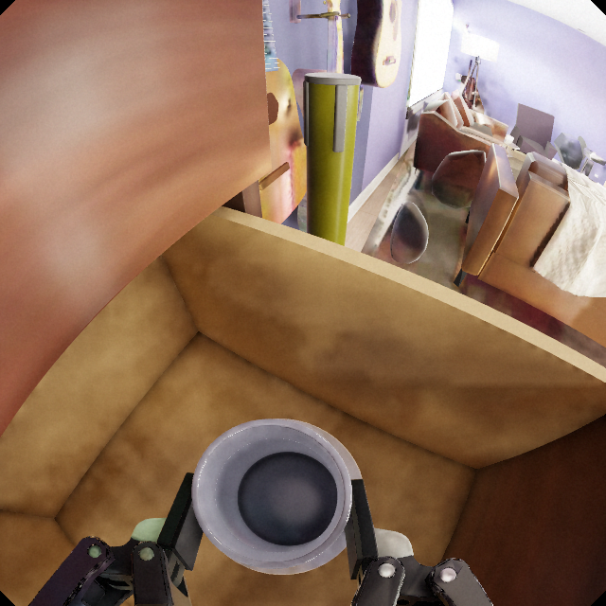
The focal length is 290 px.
Input: Estimate the distance between the camera and the point at (310, 173). A rough figure will do.
Output: 36 centimeters, roughly.
Input: is the green pole near (323, 207) behind the jar near (305, 472) depth-wise
True or false?
Output: true
Input: What's the depth of the point at (444, 254) in this frame? A rough figure will do.
Output: About 155 centimeters.
Input: How far away does the point at (240, 28) sit from the point where this was shot? A rough figure will do.
Output: 7 centimeters or so.
Input: Looking at this photo, what's the depth of the point at (443, 317)? A rough figure will do.
Output: About 12 centimeters.
